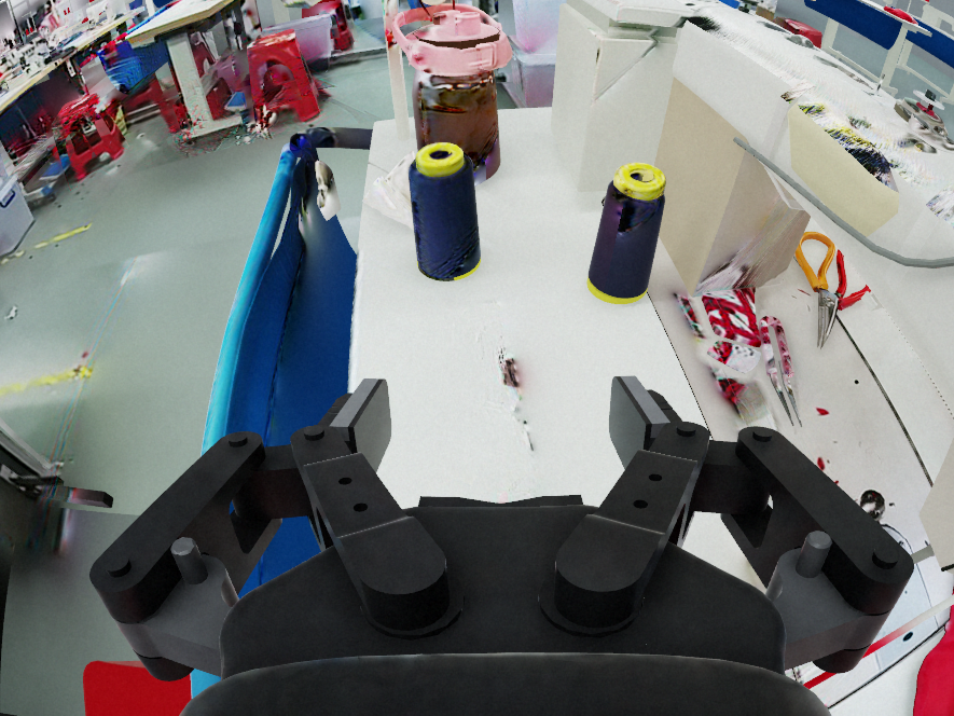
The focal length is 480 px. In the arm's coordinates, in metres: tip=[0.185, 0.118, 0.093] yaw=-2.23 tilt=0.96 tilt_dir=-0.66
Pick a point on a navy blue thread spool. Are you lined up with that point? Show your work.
Navy blue thread spool: pixel (445, 236)
Where the gripper would land if lowered vertically: (500, 525)
Error right in the image ≈ -0.040 m
Error up in the image ≈ 0.200 m
Image right, in the arm's axes = (cos(yaw), sin(yaw)) = (cos(-2.23), sin(-2.23)) = (-0.612, -0.790)
Image up, in the arm's axes = (-sin(yaw), cos(yaw)) = (0.790, -0.612)
Move = error right × image right + error up × image up = -0.040 × (-0.612, -0.790) + 0.200 × (0.790, -0.612) = (0.182, -0.091) m
Goal = tip + move = (0.185, 0.118) + (0.182, -0.091) = (0.367, 0.027) m
Length of the move = √(0.182² + (-0.091)²) = 0.203 m
Lined up (within 0.02 m)? 0.203 ≥ 0.02, so no
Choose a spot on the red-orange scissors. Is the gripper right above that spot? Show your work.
Red-orange scissors: pixel (839, 303)
Where the gripper would land if lowered vertically: (500, 525)
Error right in the image ≈ 0.317 m
Error up in the image ≈ 0.167 m
Image right, in the arm's axes = (cos(yaw), sin(yaw)) = (cos(-2.23), sin(-2.23)) = (-0.612, -0.790)
Image up, in the arm's axes = (-sin(yaw), cos(yaw)) = (0.790, -0.612)
Move = error right × image right + error up × image up = 0.317 × (-0.612, -0.790) + 0.167 × (0.790, -0.612) = (-0.062, -0.353) m
Goal = tip + move = (0.185, 0.118) + (-0.062, -0.353) = (0.123, -0.235) m
Length of the move = √((-0.062)² + (-0.353)²) = 0.358 m
Lined up (within 0.02 m)? 0.358 ≥ 0.02, so no
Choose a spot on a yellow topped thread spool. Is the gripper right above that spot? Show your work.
Yellow topped thread spool: pixel (647, 184)
Where the gripper would land if lowered vertically: (500, 525)
Error right in the image ≈ 0.099 m
Error up in the image ≈ 0.183 m
Image right, in the arm's axes = (cos(yaw), sin(yaw)) = (cos(-2.23), sin(-2.23)) = (-0.612, -0.790)
Image up, in the arm's axes = (-sin(yaw), cos(yaw)) = (0.790, -0.612)
Move = error right × image right + error up × image up = 0.099 × (-0.612, -0.790) + 0.183 × (0.790, -0.612) = (0.084, -0.190) m
Goal = tip + move = (0.185, 0.118) + (0.084, -0.190) = (0.269, -0.072) m
Length of the move = √(0.084² + (-0.190)²) = 0.208 m
Lined up (within 0.02 m)? 0.208 ≥ 0.02, so no
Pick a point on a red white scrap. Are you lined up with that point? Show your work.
Red white scrap: pixel (737, 306)
Where the gripper would land if lowered vertically: (500, 525)
Error right in the image ≈ 0.200 m
Error up in the image ≈ 0.165 m
Image right, in the arm's axes = (cos(yaw), sin(yaw)) = (cos(-2.23), sin(-2.23)) = (-0.612, -0.790)
Image up, in the arm's axes = (-sin(yaw), cos(yaw)) = (0.790, -0.612)
Move = error right × image right + error up × image up = 0.200 × (-0.612, -0.790) + 0.165 × (0.790, -0.612) = (0.008, -0.259) m
Goal = tip + move = (0.185, 0.118) + (0.008, -0.259) = (0.193, -0.141) m
Length of the move = √(0.008² + (-0.259)²) = 0.259 m
Lined up (within 0.02 m)? 0.259 ≥ 0.02, so no
